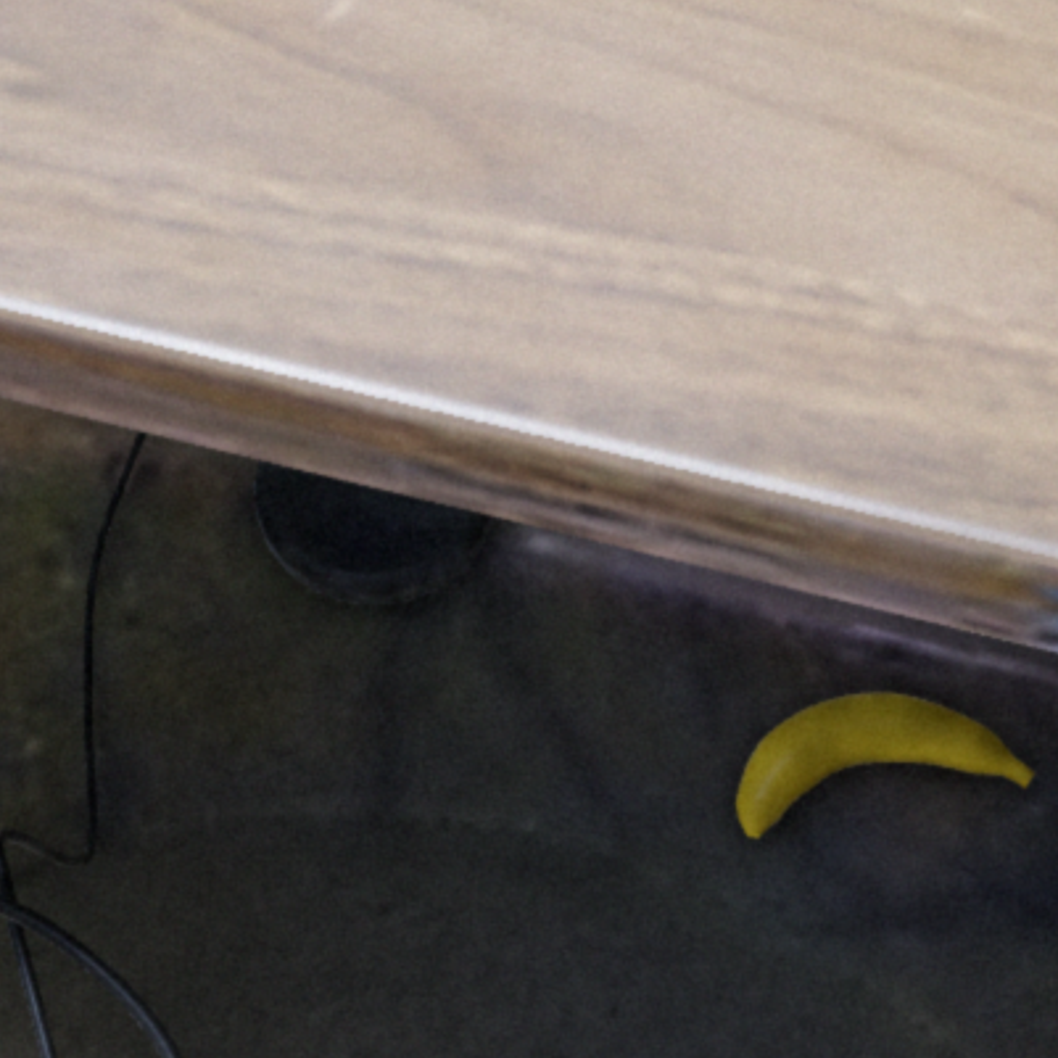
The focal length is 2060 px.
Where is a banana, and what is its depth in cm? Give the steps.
Location: (906, 732)
Edges: (741, 776), (991, 731)
Size in the image = sqrt((991 - 741)**2 + (776 - 731)**2) = 254 px
True size ~ 13.8 cm
Distance from the camera = focal length * true size / size in the image = 2060 * 13.8 / 254 = 111.9 cm
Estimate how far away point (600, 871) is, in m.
1.100
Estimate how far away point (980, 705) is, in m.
1.152
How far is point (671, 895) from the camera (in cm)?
109.4
